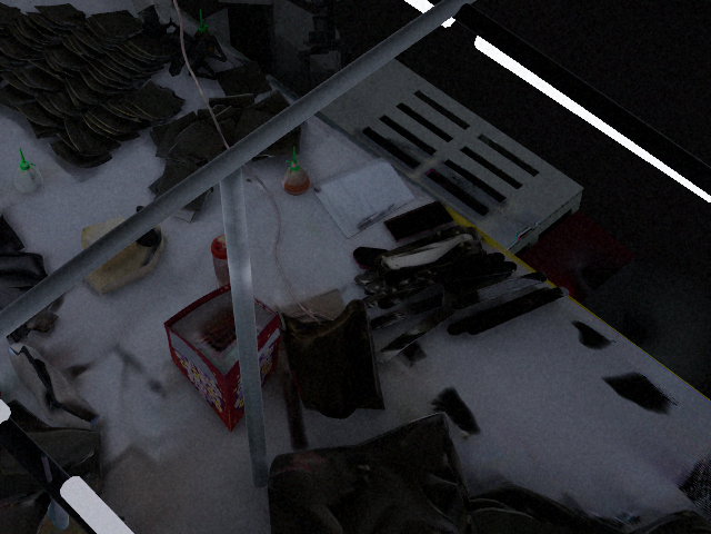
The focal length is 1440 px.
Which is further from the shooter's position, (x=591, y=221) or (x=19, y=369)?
(x=591, y=221)

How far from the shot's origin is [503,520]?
3.073 metres

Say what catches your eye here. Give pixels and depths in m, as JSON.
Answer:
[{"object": "squeeze bottle", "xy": [22, 179], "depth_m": 3.803}, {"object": "white notepad", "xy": [340, 190], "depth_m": 3.833}, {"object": "dark rectangular block", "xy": [408, 223], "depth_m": 3.749}]

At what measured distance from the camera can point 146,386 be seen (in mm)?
3446

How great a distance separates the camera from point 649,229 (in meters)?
4.716

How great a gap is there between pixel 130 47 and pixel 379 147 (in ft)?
2.527

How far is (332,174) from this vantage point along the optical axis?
387.5cm

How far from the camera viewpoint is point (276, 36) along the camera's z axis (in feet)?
15.239

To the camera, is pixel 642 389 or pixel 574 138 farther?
pixel 574 138

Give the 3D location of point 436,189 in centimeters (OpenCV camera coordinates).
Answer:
(22.6, -21.7, 404.6)

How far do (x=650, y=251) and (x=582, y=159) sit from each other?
1.462ft

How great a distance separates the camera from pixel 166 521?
3.219 metres

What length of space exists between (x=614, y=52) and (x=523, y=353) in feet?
6.809

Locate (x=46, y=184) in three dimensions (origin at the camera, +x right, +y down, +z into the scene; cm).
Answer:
(-82.8, -22.1, 385.9)

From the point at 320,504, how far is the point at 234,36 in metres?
1.852

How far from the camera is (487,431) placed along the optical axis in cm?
336.2

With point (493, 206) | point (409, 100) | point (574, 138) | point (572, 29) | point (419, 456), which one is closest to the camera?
point (419, 456)

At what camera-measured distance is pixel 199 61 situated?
4114 mm
